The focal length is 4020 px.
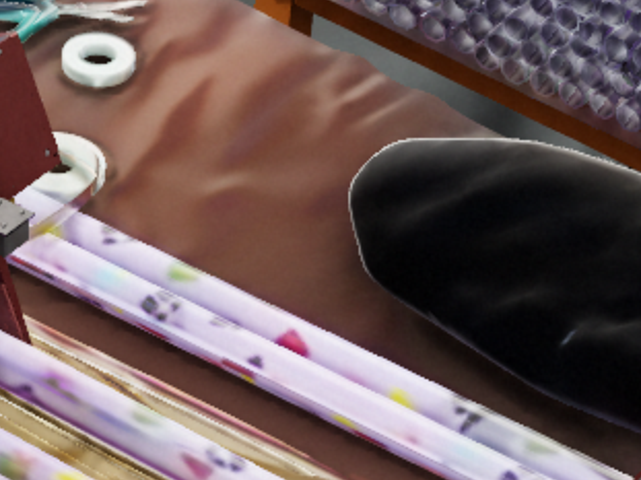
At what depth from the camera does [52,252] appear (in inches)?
98.51

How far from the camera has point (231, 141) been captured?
2.652m

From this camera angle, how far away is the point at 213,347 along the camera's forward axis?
2453 mm

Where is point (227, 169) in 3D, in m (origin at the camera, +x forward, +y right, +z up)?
(2.625, -0.061, 0.046)

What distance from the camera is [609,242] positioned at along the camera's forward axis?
251.6cm

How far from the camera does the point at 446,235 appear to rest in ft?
8.202

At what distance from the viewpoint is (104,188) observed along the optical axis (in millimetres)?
2598

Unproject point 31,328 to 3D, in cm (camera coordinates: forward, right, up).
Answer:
(247.2, -17.7, -5.4)

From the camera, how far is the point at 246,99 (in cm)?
269.1

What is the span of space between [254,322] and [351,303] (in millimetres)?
88

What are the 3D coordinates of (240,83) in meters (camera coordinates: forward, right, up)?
(2.702, -0.054, 0.105)

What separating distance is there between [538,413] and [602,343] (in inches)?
2.80

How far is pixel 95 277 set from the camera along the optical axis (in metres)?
2.488

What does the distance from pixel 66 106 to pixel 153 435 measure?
470 millimetres

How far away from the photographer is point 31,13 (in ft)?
8.944
